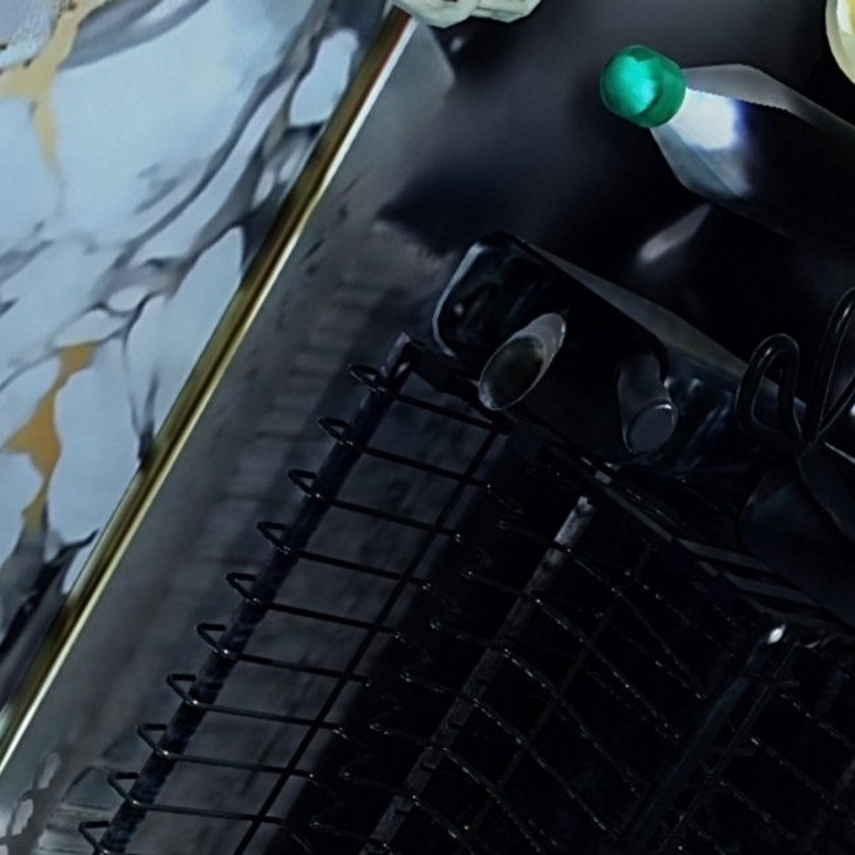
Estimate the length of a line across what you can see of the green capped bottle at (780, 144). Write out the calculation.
Physical size ≈ 6.4 cm
Edges: (742, 216), (806, 97)
Apparent size = √((806 - 742)² + (216 - 97)²) = 135 px
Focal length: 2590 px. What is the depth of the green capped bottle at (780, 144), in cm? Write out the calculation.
Depth = focal length · physical size / apparent size = 2590 · 6.4 / 135 = 122.8 cm
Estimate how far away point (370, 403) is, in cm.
111.1
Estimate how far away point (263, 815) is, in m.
1.205
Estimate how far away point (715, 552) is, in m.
1.035
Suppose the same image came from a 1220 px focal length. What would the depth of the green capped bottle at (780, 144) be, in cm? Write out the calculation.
Depth = focal length · physical size / apparent size = 1220 · 6.4 / 135 = 57.8 cm
